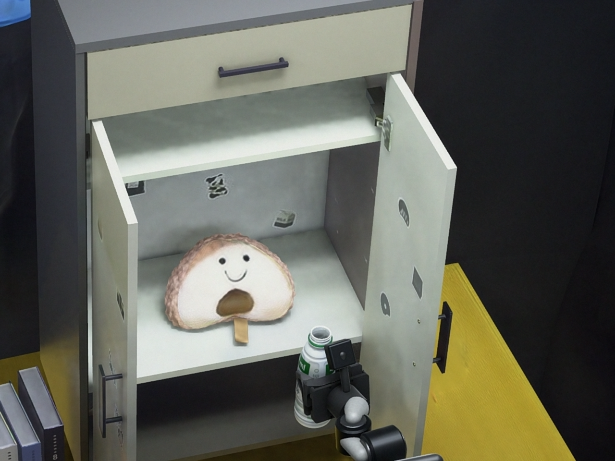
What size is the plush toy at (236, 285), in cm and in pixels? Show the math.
Actual size ≈ 21.2 cm
Edges: (173, 270), (292, 300)
Size in pixels = √((292 − 173)² + (300 − 270)²) = 123 px
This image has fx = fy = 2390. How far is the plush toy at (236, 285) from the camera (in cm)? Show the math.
Depth = focal length × actual size ÷ size in pixels = 2390 × 21.2 ÷ 123 = 411.9 cm
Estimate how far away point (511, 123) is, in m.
4.554
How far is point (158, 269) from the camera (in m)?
4.210
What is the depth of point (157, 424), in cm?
420.0
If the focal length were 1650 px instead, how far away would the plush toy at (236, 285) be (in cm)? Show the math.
Depth = focal length × actual size ÷ size in pixels = 1650 × 21.2 ÷ 123 = 284.4 cm
